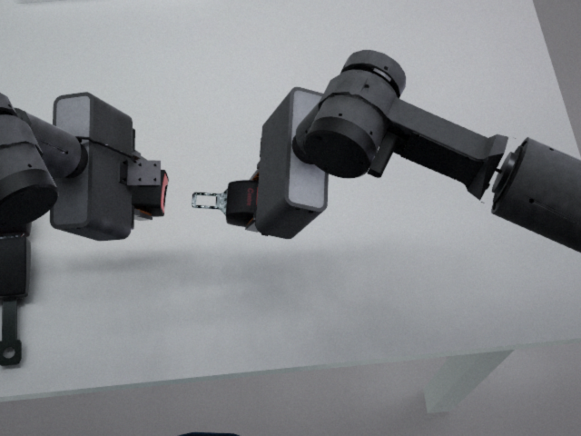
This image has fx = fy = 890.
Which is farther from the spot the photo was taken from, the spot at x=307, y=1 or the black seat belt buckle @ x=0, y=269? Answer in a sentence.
It's the spot at x=307, y=1.
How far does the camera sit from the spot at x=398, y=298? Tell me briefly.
About 1141 mm.
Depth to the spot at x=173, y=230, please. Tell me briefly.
Maybe 1165 mm.
